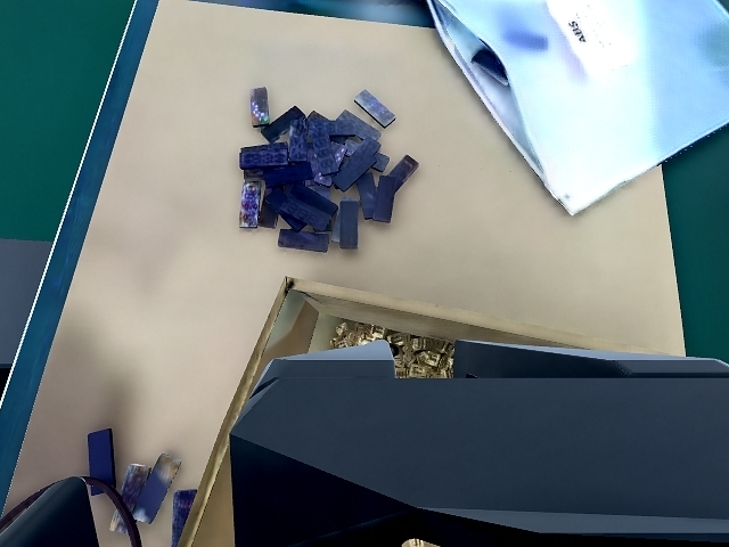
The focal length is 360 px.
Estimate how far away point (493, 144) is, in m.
0.216
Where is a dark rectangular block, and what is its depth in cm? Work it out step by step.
Position in the image: (349, 230)
Edges: (349, 200), (349, 249)
Size in pixels = 249 - 200 = 49 px
Actual size ≈ 2.9 cm
Depth = focal length · actual size / size in pixels = 360 · 2.9 / 49 = 21.3 cm
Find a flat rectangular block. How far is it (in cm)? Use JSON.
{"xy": [158, 490], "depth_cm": 16.5}
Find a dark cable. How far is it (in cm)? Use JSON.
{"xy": [133, 540], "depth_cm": 14.7}
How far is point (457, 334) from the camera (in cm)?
15.4
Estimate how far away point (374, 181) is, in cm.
20.6
